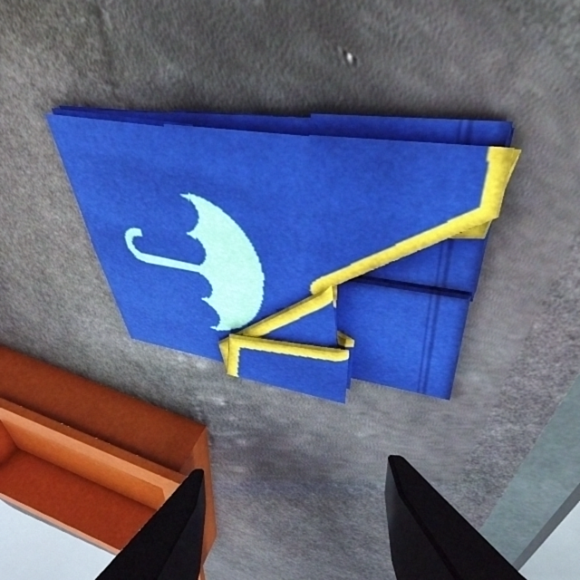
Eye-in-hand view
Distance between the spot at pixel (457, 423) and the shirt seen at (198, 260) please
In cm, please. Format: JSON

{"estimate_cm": 19.4}

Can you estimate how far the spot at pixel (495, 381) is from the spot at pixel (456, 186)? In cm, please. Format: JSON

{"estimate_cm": 13.3}

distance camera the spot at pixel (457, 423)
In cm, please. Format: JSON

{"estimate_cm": 29.7}

